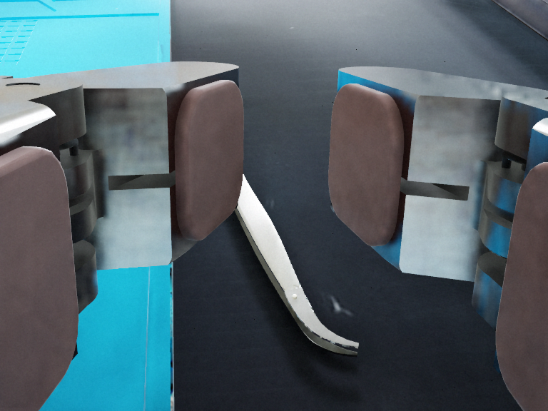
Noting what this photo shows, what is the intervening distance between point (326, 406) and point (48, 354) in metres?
0.076

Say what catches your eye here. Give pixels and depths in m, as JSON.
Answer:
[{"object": "curved metal tweezers", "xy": [295, 296], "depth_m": 0.149}]

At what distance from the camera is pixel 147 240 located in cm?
11.1

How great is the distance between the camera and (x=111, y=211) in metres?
0.107

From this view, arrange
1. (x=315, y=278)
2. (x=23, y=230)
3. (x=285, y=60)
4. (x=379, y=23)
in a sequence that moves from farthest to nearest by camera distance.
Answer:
1. (x=379, y=23)
2. (x=285, y=60)
3. (x=315, y=278)
4. (x=23, y=230)

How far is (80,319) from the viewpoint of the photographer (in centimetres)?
14.9

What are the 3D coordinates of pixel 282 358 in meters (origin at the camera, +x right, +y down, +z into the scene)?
(0.002, 0.036, 0.142)

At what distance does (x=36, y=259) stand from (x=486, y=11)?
34.3cm

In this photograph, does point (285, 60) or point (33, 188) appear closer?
point (33, 188)

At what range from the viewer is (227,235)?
0.179 metres

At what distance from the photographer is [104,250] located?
0.359ft

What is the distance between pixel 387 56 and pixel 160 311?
19.3cm

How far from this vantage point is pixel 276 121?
23.7 cm

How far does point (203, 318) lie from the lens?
0.152 meters

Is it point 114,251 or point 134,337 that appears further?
point 134,337

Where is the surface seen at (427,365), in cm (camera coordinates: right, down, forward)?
(3.6, 3.7, 14.1)

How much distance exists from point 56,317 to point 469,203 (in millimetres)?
70

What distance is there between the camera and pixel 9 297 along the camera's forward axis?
0.202ft
